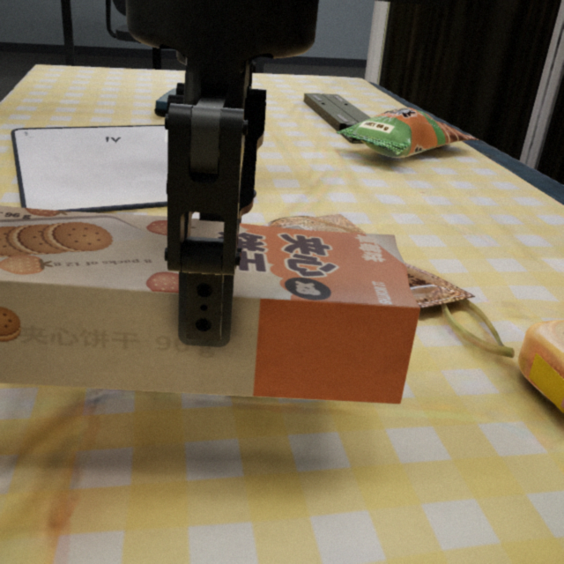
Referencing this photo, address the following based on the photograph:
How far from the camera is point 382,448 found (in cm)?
33.6

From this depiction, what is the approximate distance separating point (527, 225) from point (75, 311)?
1.711ft

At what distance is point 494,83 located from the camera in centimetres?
147.7

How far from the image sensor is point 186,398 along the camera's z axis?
0.361m

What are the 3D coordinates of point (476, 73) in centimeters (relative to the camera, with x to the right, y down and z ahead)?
(46.6, -49.9, 150.9)

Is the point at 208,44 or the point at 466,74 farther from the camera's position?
the point at 466,74

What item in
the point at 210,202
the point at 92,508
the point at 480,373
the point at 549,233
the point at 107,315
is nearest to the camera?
the point at 210,202

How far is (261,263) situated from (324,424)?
4.34 inches

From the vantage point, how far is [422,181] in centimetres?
75.7

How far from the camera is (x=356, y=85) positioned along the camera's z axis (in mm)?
1309

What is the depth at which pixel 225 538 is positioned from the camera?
277 mm

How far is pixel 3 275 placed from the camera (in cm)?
26.2

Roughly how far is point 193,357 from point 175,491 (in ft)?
0.233

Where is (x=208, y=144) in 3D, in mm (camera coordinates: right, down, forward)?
(-24, -45, 206)

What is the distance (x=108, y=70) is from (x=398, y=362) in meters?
1.156

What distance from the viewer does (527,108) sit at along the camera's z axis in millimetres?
1431

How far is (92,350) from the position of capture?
27.4 centimetres

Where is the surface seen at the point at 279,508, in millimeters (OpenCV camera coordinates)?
(-1, 106, 294)

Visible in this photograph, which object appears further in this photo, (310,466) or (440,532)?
(310,466)

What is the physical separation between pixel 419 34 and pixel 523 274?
1.242 meters

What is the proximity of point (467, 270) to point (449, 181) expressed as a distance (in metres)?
0.257

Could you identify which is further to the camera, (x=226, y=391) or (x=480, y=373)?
(x=480, y=373)

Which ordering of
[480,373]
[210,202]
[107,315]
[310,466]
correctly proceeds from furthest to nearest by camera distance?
[480,373]
[310,466]
[107,315]
[210,202]
